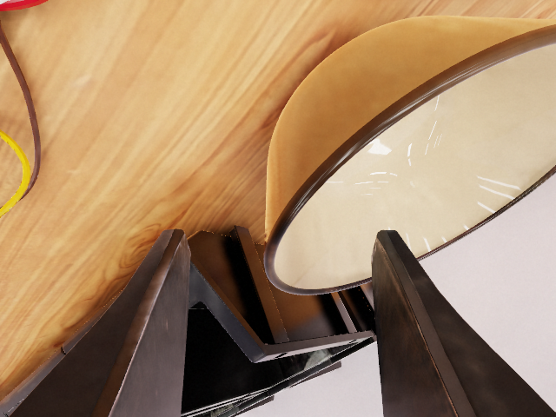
Which one is more in the foreground, pixel <133, 360> or the yellow cable at <22, 155>?
Answer:
Pixel <133, 360>
The brown cable at <3, 43> — depth?
Answer:
About 8 centimeters
Tell me the distance from the viewpoint to pixel <196, 10>.
Answer:
About 10 centimeters
Could you tell me how far apart the brown cable at <3, 43> and the yellow cable at <22, 155> really are?
Answer:
About 3 centimeters
Which of pixel <378, 390> or pixel <362, 144> is the shorter distance from the camera?
Answer:
Pixel <362, 144>
Between pixel <133, 360> and pixel <378, 390>, how far is it?
Answer:
About 43 centimeters
What's the depth to pixel <171, 288>?
Answer:
About 9 centimeters
From the camera, how far is pixel <172, 388>?
Answer:
About 9 centimeters
